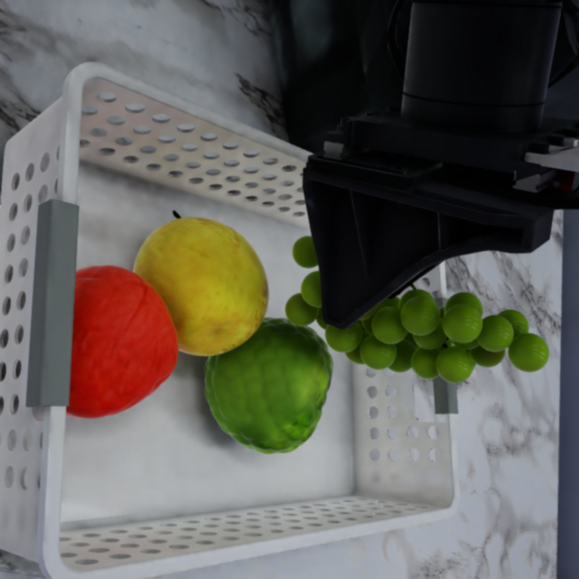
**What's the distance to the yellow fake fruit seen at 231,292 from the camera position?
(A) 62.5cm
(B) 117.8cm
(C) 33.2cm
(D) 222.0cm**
(C) 33.2cm

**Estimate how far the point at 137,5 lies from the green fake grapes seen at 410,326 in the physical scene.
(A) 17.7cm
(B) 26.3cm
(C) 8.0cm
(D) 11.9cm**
(B) 26.3cm

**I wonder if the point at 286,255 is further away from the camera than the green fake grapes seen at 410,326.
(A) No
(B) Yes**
(B) Yes

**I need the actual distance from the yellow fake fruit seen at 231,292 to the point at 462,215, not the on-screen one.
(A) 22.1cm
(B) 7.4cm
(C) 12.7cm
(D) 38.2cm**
(C) 12.7cm

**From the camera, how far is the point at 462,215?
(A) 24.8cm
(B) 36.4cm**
(A) 24.8cm

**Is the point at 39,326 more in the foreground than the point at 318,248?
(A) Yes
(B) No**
(A) Yes

